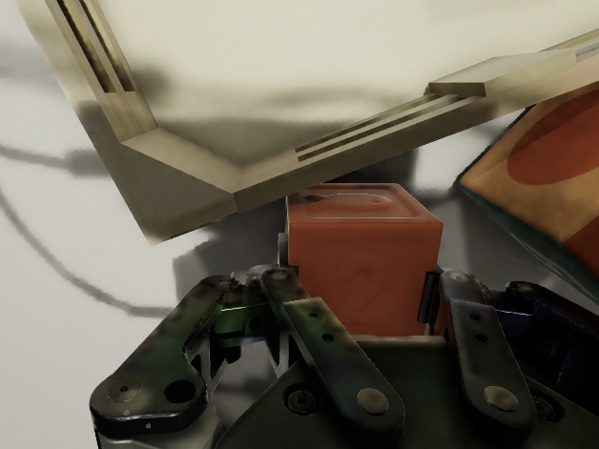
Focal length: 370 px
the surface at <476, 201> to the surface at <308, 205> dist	8.9 cm.
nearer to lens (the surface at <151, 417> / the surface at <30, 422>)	The surface at <151, 417>.
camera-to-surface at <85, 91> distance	12.0 cm.
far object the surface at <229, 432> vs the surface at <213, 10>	The surface at <213, 10>.
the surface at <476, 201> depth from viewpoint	18.3 cm.
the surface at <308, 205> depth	14.6 cm.
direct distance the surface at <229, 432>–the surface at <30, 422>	25.4 cm.
